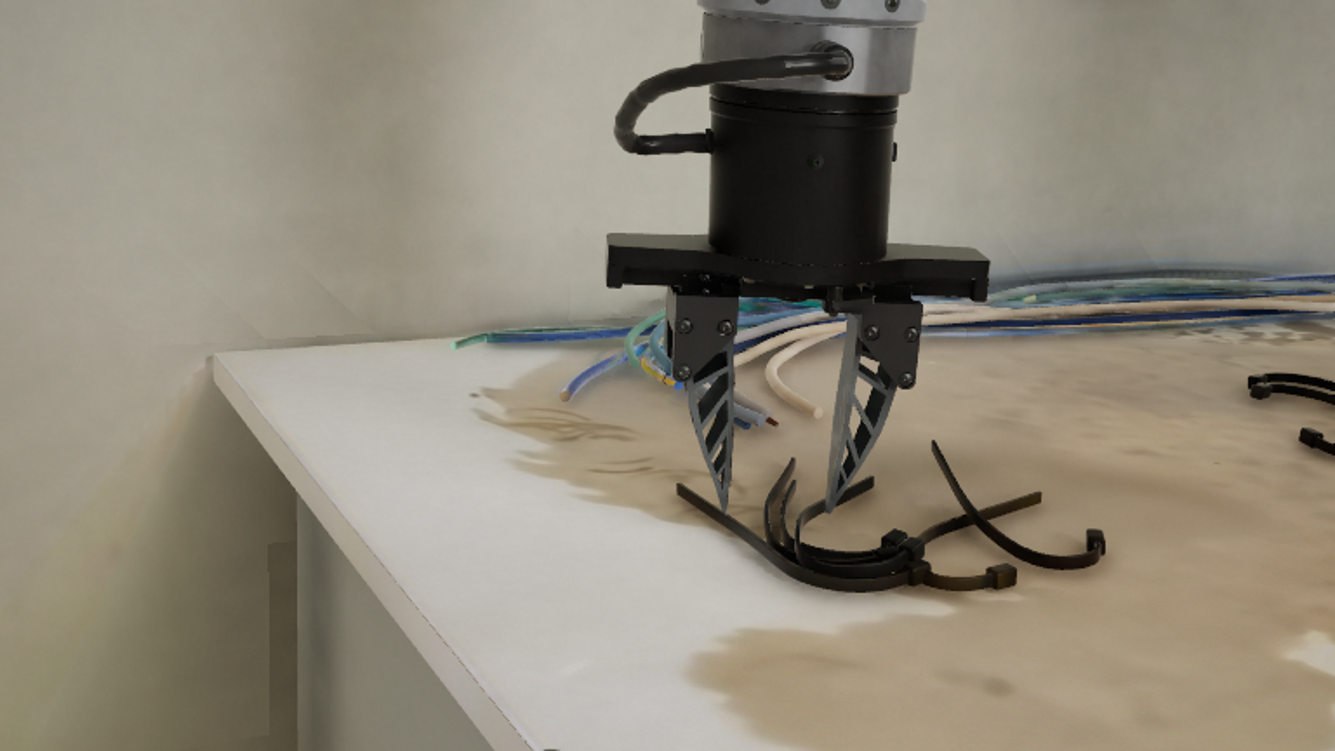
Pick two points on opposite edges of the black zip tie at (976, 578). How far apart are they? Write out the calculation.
Actual size ≈ 3.5 cm
Endpoints: (924, 584), (1016, 575)
Size in the image = √((1016 − 924)² + (584 − 575)²) = 92 px
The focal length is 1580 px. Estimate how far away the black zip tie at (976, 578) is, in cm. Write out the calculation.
Depth = focal length × actual size / size in the image = 1580 × 3.5 / 92 = 60.1 cm
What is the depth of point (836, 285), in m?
0.56
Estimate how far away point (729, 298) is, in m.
0.58
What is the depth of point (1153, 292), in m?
1.10
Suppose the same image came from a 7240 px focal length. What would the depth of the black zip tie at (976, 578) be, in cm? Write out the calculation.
Depth = focal length × actual size / size in the image = 7240 × 3.5 / 92 = 275.4 cm
